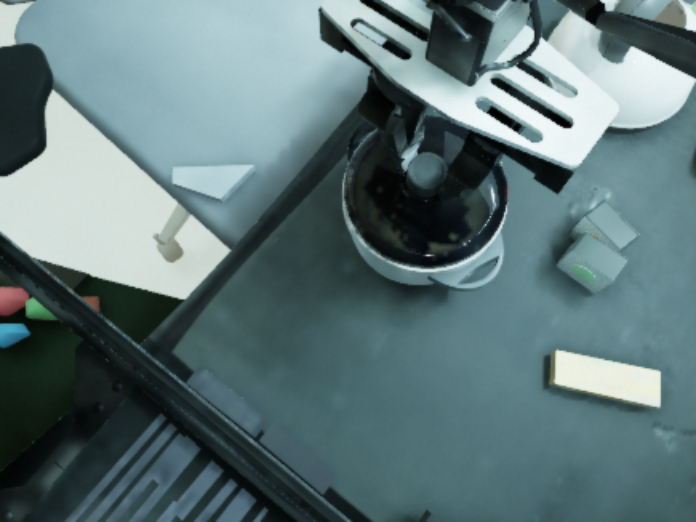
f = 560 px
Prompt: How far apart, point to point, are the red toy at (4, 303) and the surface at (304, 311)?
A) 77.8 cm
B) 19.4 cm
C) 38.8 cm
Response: C) 38.8 cm

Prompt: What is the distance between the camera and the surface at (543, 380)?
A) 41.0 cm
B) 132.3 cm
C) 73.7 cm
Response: A) 41.0 cm

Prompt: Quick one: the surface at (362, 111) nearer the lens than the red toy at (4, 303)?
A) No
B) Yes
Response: B) Yes

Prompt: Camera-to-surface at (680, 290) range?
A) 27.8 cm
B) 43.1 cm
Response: B) 43.1 cm

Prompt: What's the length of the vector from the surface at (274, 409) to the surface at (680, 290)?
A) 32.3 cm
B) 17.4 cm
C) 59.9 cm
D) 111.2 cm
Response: A) 32.3 cm

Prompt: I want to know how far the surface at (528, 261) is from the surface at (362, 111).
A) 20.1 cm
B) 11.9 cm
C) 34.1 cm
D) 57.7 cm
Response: A) 20.1 cm

